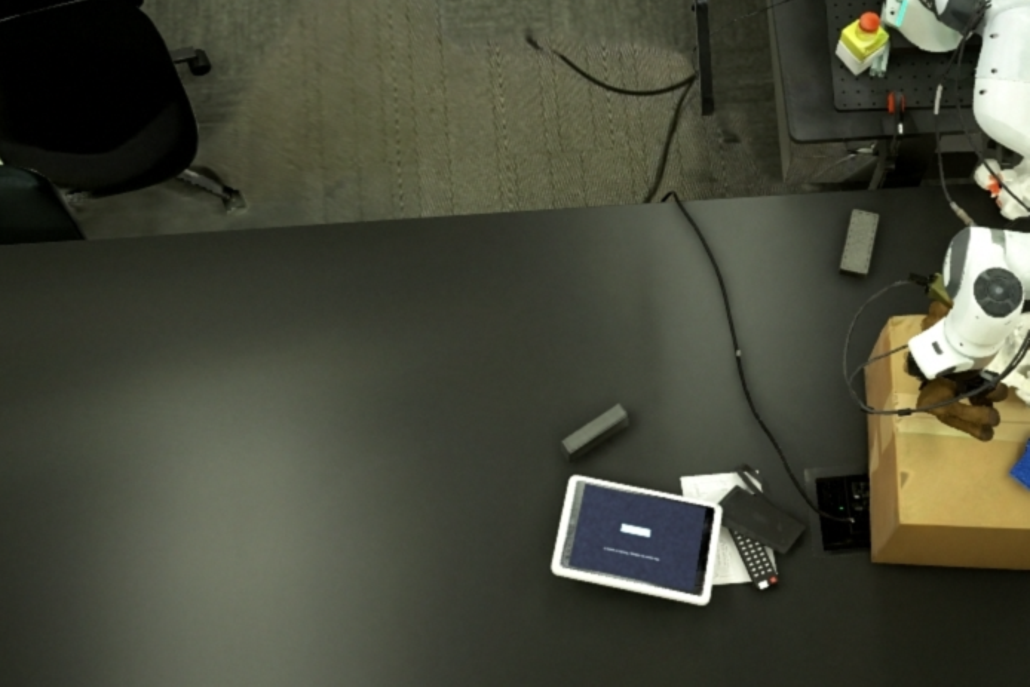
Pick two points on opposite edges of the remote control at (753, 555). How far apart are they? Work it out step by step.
Physical size ≈ 9.6 cm
Opposite edges: (744, 535), (768, 587)
Apparent size = √((768 - 744)² + (587 - 535)²) = 57 px
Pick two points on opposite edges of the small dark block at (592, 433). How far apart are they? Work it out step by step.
Physical size ≈ 13.3 cm
Opposite edges: (563, 453), (626, 412)
Apparent size = √((626 - 563)² + (453 - 412)²) = 75 px
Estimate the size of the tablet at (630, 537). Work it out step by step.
Physical size ≈ 27.0 cm
Opposite edges: (559, 523), (715, 555)
Apparent size = √((715 - 559)² + (555 - 523)²) = 159 px
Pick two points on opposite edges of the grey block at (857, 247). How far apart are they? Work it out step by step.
Physical size ≈ 12.9 cm
Opposite edges: (851, 277), (866, 212)
Apparent size = √((866 - 851)² + (277 - 212)²) = 67 px
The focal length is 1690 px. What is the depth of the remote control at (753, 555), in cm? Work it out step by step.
Depth = focal length × physical size / apparent size = 1690 × 9.6 / 57 = 284.6 cm
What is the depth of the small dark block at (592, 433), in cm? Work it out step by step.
Depth = focal length × physical size / apparent size = 1690 × 13.3 / 75 = 299.7 cm
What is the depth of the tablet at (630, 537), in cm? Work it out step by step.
Depth = focal length × physical size / apparent size = 1690 × 27.0 / 159 = 287.0 cm
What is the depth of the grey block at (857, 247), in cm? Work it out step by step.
Depth = focal length × physical size / apparent size = 1690 × 12.9 / 67 = 325.4 cm
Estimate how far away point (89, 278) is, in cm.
322.0
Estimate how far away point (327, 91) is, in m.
4.17
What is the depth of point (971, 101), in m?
3.07
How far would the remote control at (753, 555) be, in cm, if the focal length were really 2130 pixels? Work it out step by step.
Depth = focal length × physical size / apparent size = 2130 × 9.6 / 57 = 358.7 cm
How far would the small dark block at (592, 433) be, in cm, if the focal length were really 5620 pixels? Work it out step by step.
Depth = focal length × physical size / apparent size = 5620 × 13.3 / 75 = 996.6 cm
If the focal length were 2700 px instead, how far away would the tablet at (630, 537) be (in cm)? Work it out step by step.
Depth = focal length × physical size / apparent size = 2700 × 27.0 / 159 = 458.5 cm
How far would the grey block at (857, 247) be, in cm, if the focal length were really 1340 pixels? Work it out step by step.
Depth = focal length × physical size / apparent size = 1340 × 12.9 / 67 = 258.0 cm
